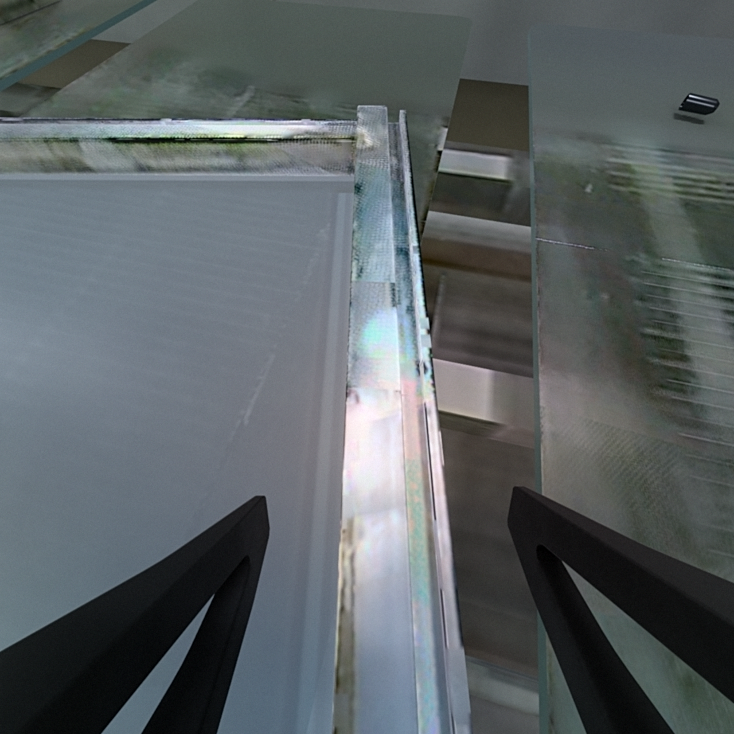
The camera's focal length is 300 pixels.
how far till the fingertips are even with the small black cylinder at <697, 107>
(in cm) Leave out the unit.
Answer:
26.2
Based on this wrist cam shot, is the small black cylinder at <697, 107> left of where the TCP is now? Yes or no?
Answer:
No.
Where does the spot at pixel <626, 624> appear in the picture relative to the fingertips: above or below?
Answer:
Below.
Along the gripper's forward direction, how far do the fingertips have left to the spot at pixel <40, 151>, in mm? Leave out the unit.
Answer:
187
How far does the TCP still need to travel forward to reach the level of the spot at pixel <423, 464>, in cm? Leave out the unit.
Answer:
3.3
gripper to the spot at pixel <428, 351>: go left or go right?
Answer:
right
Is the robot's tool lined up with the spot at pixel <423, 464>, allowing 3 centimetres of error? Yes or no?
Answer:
Yes.
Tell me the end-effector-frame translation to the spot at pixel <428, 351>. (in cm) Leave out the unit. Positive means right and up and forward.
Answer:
2.2, 3.1, 6.1
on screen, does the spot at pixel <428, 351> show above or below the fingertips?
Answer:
Above.
